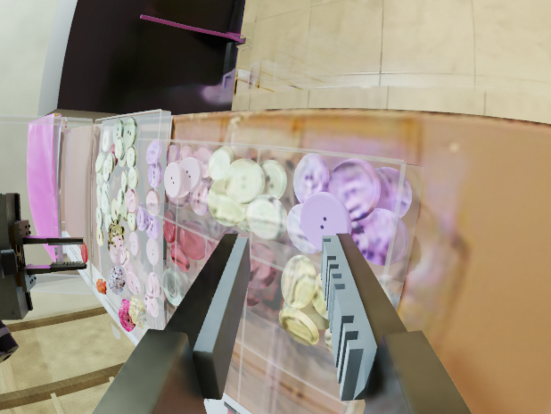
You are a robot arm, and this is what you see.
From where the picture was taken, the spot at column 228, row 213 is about 17 centimeters away.
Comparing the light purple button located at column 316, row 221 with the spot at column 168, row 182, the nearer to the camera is the light purple button located at column 316, row 221.
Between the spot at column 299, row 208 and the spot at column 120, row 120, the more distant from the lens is the spot at column 120, row 120.
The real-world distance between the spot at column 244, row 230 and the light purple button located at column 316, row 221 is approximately 6 centimeters.
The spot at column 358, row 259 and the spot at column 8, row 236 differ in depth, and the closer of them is the spot at column 358, row 259.
